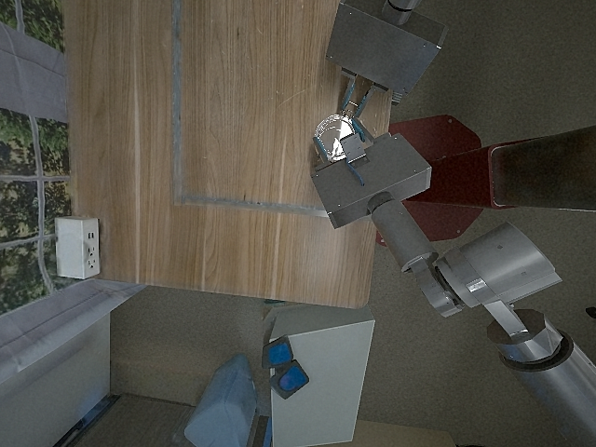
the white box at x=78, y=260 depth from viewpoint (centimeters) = 57
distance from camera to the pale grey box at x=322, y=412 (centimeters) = 128
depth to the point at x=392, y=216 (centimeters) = 31
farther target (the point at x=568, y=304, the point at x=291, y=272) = point at x=568, y=304
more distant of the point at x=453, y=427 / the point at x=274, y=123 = point at x=453, y=427
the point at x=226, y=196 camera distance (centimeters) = 58
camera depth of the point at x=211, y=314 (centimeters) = 156
